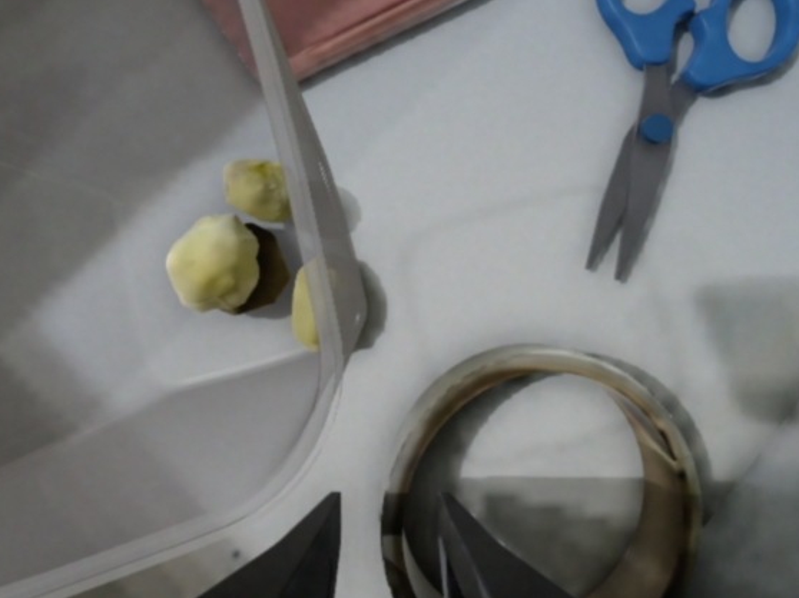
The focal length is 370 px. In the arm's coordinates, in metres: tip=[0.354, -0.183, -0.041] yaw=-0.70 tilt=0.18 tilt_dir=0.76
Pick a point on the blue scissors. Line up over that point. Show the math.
Blue scissors: at (642, 162)
Where the gripper would land: (389, 490)
Offset right in the picture: about 0.086 m
Offset up in the picture: about 0.105 m
Picture right, in the arm's axes = (cos(yaw), sin(yaw)) = (cos(-0.70), sin(-0.70)) = (0.765, -0.644)
Picture up, in the arm's axes = (-sin(yaw), cos(yaw)) = (0.644, 0.765)
Move = offset right * picture right + offset up * picture up = 0.086 * (0.765, -0.644) + 0.105 * (0.644, 0.765) = (0.133, 0.025) m
Goal = tip + move = (0.354, -0.183) + (0.133, 0.025) = (0.487, -0.158) m
Length of the move = sqrt(0.133^2 + 0.025^2) = 0.135 m
Already lined up (within 0.02 m)? 0.135 >= 0.02, so no
